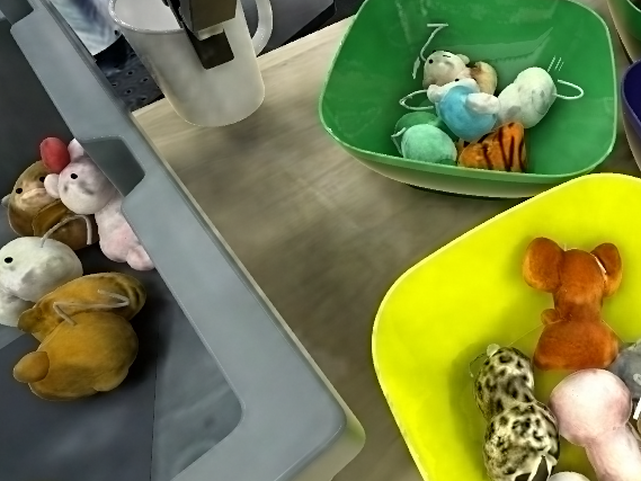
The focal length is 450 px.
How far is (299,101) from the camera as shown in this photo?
0.433 metres

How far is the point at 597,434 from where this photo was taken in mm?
201

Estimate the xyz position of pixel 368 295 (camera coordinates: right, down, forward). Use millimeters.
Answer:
(40, 38, 317)

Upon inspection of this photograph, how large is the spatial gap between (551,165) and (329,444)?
11.06 inches

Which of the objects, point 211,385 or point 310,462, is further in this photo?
point 211,385

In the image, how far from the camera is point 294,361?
0.125m

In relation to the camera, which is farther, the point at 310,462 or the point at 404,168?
the point at 404,168

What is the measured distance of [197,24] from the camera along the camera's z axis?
284mm

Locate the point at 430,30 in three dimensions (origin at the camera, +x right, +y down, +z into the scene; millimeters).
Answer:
(101, -183, 377)

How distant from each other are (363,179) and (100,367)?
0.204 meters

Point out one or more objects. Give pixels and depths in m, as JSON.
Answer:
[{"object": "orange-brown plush animal", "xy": [577, 313], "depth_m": 0.225}]

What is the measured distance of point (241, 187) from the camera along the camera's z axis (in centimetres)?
39.3

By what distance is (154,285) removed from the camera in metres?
0.344

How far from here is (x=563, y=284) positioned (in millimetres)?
229

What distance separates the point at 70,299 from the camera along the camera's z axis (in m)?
0.306

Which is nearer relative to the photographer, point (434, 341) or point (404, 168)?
point (434, 341)

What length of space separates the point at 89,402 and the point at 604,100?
0.370 meters

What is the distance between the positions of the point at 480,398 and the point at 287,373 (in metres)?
0.154
